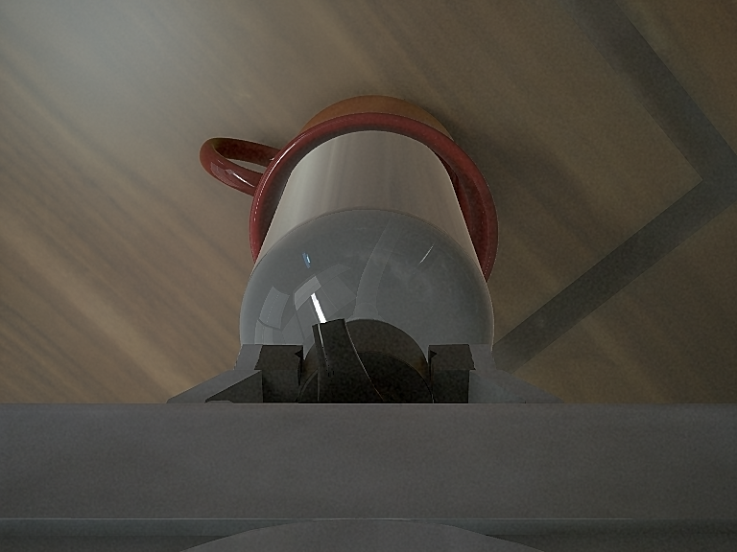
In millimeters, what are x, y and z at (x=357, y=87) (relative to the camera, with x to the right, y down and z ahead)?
(-5, -82, 379)

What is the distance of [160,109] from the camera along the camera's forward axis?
1.256 ft

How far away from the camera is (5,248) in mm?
406

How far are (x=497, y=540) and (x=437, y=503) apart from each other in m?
0.048

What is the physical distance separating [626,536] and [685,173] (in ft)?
0.965

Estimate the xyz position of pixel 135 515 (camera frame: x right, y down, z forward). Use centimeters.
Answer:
(-3.4, 3.5, 12.9)

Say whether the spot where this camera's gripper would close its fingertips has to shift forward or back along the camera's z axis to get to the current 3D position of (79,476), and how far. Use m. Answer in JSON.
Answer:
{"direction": "back", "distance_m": 0.078}

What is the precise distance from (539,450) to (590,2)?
0.271m

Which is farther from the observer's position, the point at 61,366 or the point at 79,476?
the point at 61,366

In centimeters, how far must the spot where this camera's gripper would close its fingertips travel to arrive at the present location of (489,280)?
20.2

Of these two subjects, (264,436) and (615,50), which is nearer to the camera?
(264,436)

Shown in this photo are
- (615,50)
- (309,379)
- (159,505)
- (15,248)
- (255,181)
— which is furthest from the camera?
(15,248)

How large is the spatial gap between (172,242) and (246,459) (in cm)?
27.4

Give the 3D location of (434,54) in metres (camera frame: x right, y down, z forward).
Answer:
(0.028, -0.095, 0.373)

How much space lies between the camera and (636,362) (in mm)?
422

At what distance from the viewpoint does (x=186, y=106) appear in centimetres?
38.2

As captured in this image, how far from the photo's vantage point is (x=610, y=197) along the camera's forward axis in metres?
0.394

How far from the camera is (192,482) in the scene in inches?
5.38

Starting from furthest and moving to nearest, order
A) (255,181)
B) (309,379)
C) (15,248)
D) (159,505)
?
(15,248) > (255,181) > (309,379) > (159,505)

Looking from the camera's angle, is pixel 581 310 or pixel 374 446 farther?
pixel 581 310

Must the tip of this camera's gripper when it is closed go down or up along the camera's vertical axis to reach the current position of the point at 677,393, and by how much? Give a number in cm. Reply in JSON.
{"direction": "down", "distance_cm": 3.5}

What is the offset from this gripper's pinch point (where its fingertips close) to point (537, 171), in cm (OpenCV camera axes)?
(7.6, -7.0, 17.5)

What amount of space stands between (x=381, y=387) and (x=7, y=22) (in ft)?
0.899

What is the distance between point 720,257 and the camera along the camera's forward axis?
1.324 feet

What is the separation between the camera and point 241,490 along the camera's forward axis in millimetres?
135

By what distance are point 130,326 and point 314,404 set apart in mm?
277

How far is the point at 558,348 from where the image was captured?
1.379ft
